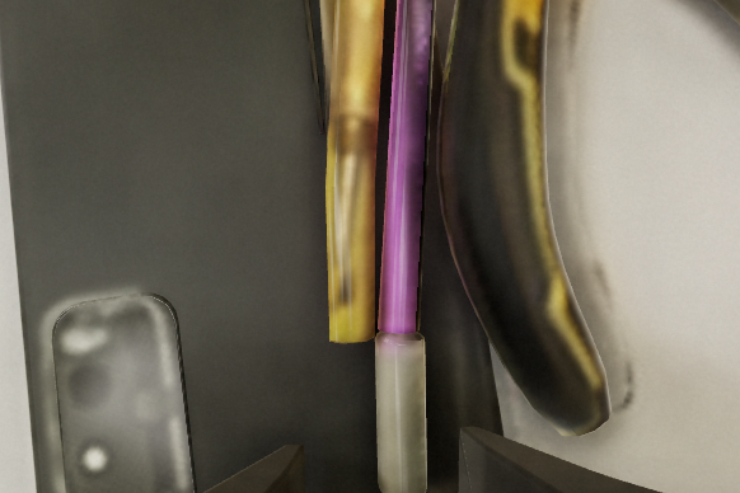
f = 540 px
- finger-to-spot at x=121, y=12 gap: 86 mm
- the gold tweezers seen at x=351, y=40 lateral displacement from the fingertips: 4 mm left
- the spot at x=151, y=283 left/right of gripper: left
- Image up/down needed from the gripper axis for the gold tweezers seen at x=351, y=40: up
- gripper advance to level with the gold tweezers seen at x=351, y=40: 9 mm
